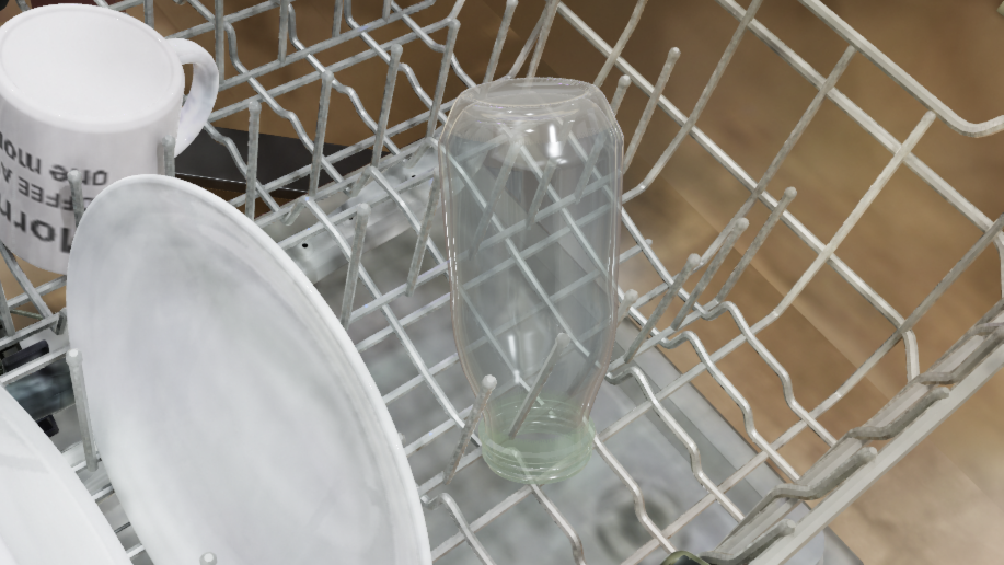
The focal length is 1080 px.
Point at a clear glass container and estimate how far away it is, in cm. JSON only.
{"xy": [551, 272], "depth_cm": 42.1}
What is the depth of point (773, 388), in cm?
129.6
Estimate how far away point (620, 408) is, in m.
1.003
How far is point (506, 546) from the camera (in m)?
0.916
